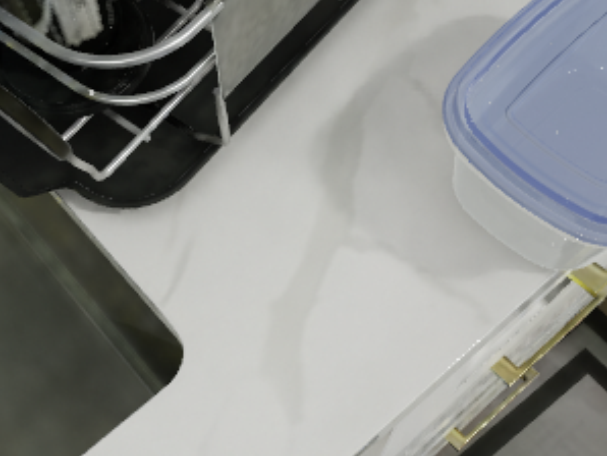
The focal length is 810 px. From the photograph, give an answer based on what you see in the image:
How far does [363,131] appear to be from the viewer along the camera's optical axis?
1.522 ft

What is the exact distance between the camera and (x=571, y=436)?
52.32 inches

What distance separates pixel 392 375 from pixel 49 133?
199mm

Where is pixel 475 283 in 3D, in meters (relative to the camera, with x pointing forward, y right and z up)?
(0.423, 0.086, -0.029)

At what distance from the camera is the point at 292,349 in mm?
404

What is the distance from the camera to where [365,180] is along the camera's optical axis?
44.9 centimetres

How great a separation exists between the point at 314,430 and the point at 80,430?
0.969 feet

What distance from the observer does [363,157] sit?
1.496 ft

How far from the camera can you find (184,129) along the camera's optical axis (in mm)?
452

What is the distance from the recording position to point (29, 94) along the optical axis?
39.5cm

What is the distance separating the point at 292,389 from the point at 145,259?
10.4 centimetres

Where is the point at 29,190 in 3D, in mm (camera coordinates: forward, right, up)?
(435, -152, 21)

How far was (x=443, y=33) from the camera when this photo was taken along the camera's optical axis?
0.497 metres
